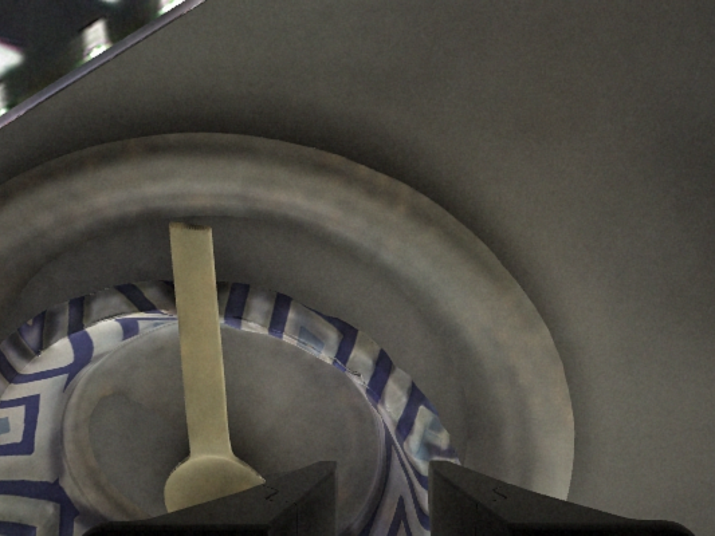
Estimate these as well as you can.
range to point (63, 129) - 11.4 inches.
range to point (651, 326) - 12.3 inches.
the beige utensil at (195, 287) depth - 10.2 inches.
lens-to-point (484, 22) distance - 10.7 inches.
sensor-to-point (315, 299) distance - 12.3 inches.
point (640, 158) range from camera - 11.3 inches.
distance camera to point (668, 429) - 13.0 inches.
